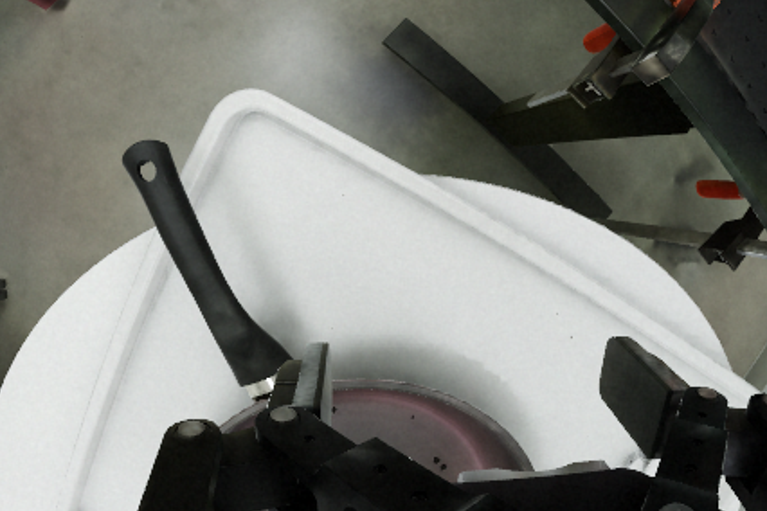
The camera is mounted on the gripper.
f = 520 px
gripper line to the frying pan at x=265, y=353, vertical (wrist cam) ... Down: 81 millimetres
the frying pan at x=265, y=353 left-right offset from the jaws ... Left: 99 millimetres
jaw alignment to pixel x=332, y=182 ... Left: 55 millimetres, up: 23 millimetres
pixel x=209, y=360 left-right offset from the jaws ... Left: 158 millimetres
distance, fingertips to pixel x=667, y=276 ... 350 millimetres
sensor-to-frying pan at x=265, y=353 distance ... 342 millimetres
